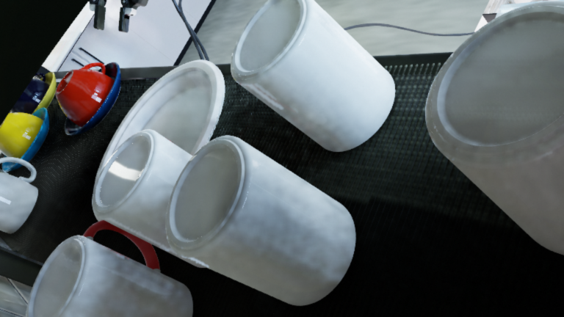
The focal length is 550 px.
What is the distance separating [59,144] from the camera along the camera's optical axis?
936 mm

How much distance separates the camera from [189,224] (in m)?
0.333

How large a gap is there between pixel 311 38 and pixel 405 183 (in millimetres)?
118

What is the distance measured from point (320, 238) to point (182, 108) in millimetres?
359

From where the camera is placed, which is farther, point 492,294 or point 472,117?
point 492,294

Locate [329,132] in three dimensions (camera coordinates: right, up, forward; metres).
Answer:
(0.036, 0.020, 0.409)

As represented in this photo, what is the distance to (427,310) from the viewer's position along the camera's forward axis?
12.47 inches

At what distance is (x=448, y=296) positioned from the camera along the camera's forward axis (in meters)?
0.312

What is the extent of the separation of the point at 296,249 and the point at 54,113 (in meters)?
0.852

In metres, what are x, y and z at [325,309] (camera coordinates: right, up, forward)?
(0.029, -0.102, 0.368)

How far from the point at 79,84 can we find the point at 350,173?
1.807 feet

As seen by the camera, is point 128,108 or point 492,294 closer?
point 492,294

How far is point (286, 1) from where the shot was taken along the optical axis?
1.285 ft

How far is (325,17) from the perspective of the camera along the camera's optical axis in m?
0.376

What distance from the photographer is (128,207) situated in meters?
0.406

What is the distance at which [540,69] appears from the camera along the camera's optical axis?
0.217m

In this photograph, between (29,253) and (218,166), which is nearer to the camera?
(218,166)
